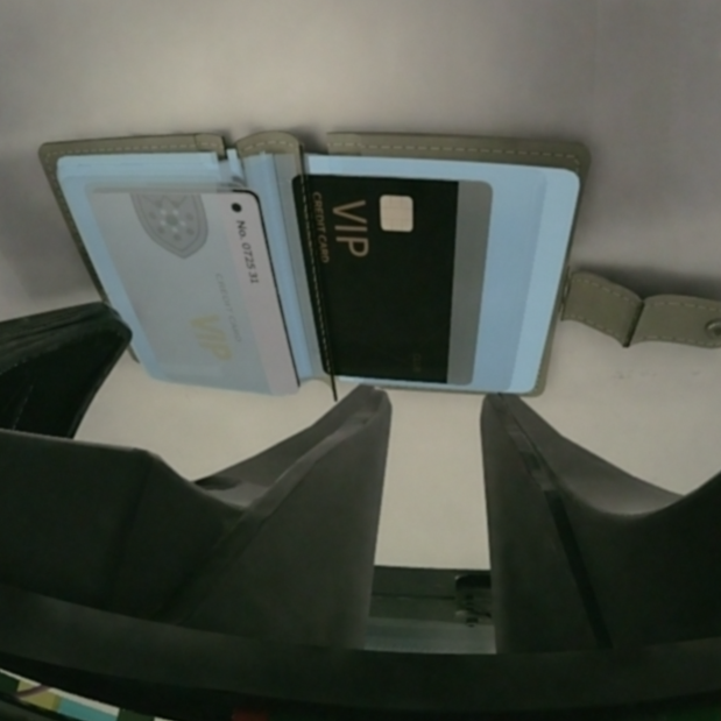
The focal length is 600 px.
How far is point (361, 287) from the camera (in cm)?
18.2
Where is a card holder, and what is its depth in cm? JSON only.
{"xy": [188, 270], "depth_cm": 16.9}
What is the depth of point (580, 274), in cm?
17.4
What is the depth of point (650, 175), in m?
0.151
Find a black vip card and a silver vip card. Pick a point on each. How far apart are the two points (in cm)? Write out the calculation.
Black vip card: pixel (398, 267), depth: about 17.5 cm
Silver vip card: pixel (275, 354), depth: about 19.3 cm
Difference across the image: about 5.0 cm
Depth difference = 19.3 - 17.5 = 1.8 cm
Straight-line distance = sqrt(difference across the image^2 + depth difference^2) = sqrt(5.0^2 + 1.8^2) = 5.3 cm
